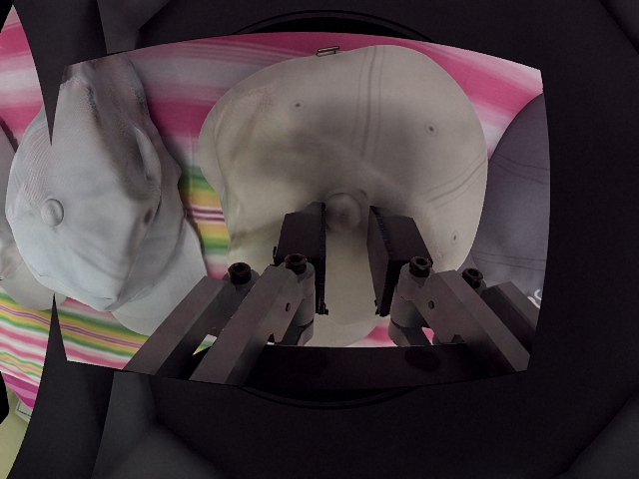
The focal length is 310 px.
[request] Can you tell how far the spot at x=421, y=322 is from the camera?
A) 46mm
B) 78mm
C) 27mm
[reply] B)
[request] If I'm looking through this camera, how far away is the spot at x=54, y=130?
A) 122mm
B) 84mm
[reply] A)
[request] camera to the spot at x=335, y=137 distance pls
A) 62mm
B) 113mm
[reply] B)
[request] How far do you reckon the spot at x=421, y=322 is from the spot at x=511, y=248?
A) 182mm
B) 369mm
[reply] A)
